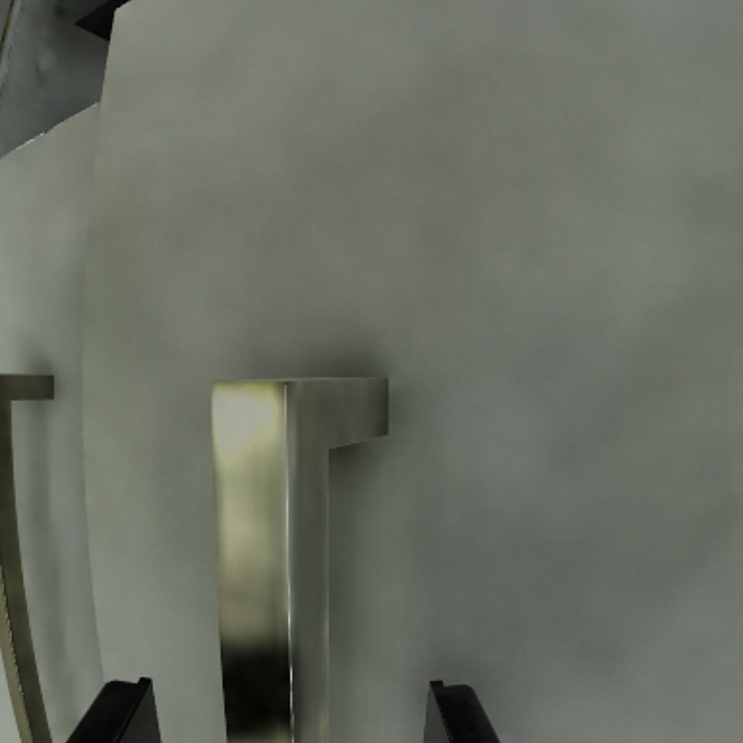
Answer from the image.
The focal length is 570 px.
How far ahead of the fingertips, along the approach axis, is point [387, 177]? 18 mm
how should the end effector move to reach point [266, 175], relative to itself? 7 mm to the left; 96 mm up; 31 mm forward
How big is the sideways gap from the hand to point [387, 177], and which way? 16 mm to the right
